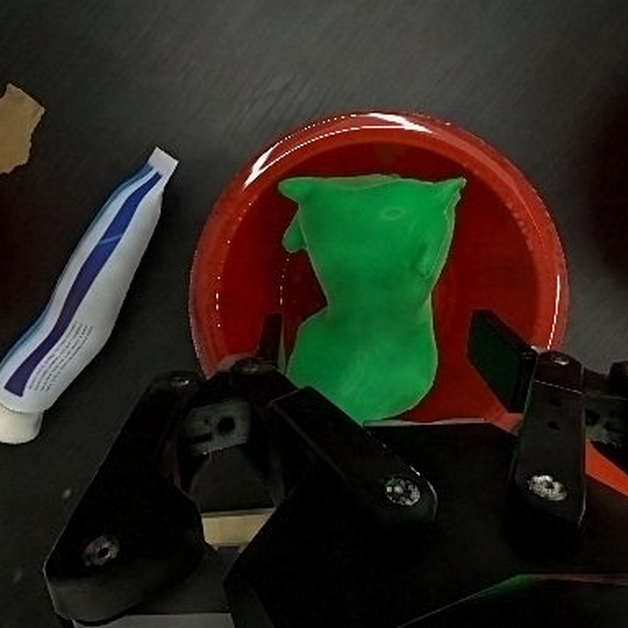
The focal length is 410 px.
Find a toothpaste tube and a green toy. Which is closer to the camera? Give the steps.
Toothpaste tube: at (31, 358), depth ≈ 21.1 cm
Green toy: at (350, 363), depth ≈ 17.9 cm
Depths: 17.9 < 21.1
Answer: green toy
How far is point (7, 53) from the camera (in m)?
0.231
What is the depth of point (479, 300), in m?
0.227
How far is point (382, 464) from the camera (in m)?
0.077
